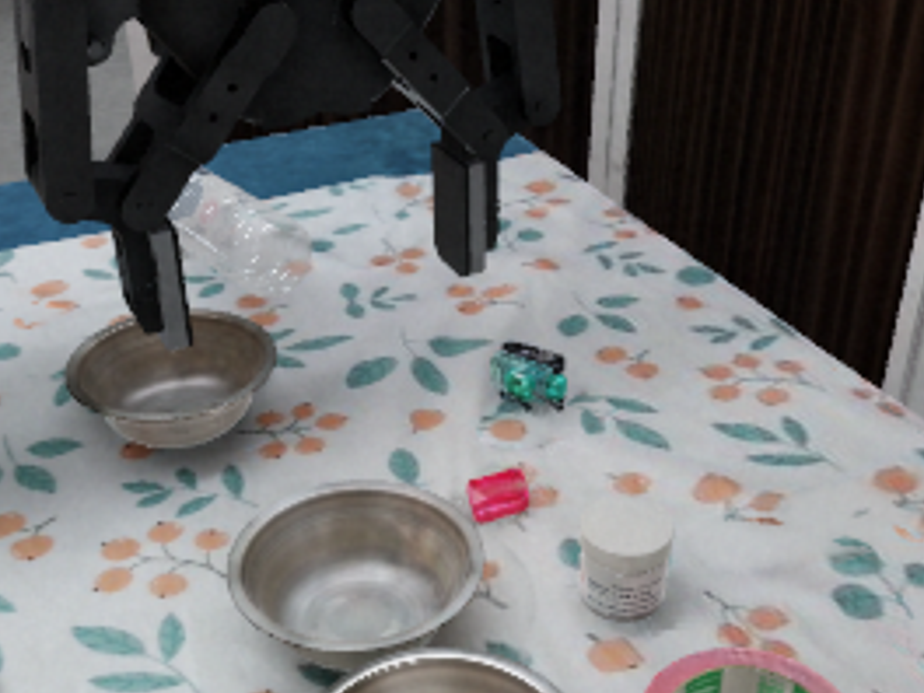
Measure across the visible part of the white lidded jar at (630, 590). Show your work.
True size ≈ 4.8 cm
Edges: (577, 586), (664, 593)
Apparent size = √((664 - 577)² + (593 - 586)²) = 87 px
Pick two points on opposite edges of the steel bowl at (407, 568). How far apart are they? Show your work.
True size ≈ 13.4 cm
Edges: (238, 611), (475, 528)
Apparent size = √((475 - 238)² + (611 - 528)²) = 251 px
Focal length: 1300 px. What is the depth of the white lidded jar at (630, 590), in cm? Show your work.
Depth = focal length × true size / apparent size = 1300 × 4.8 / 87 = 71.7 cm
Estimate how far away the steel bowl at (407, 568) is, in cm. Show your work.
Depth = focal length × true size / apparent size = 1300 × 13.4 / 251 = 69.4 cm
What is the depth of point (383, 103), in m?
1.597
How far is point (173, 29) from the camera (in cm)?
31.6
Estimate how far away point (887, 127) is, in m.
0.955
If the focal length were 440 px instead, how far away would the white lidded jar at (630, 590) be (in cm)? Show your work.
Depth = focal length × true size / apparent size = 440 × 4.8 / 87 = 24.3 cm
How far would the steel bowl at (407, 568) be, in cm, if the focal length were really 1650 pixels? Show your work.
Depth = focal length × true size / apparent size = 1650 × 13.4 / 251 = 88.1 cm
